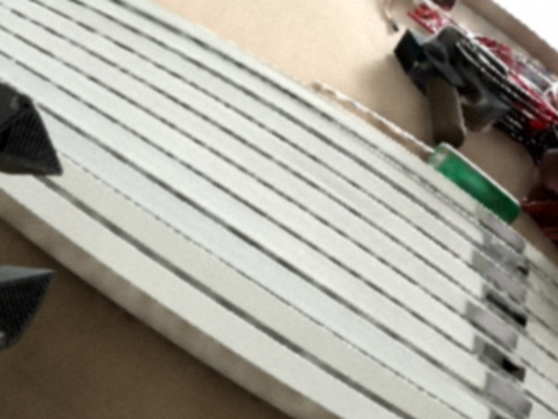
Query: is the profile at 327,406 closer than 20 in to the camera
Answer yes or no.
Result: Yes.
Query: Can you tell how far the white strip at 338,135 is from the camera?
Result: Approximately 14.2 in.
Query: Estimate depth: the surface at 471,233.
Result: Approximately 14.3 in.
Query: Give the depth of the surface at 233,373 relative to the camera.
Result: Approximately 10.5 in.
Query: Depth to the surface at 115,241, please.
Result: Approximately 9.8 in.
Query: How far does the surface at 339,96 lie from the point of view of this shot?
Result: Approximately 17.8 in.
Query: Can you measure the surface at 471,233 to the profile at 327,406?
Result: Approximately 7.8 in.
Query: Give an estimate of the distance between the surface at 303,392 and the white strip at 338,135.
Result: Approximately 7.9 in.
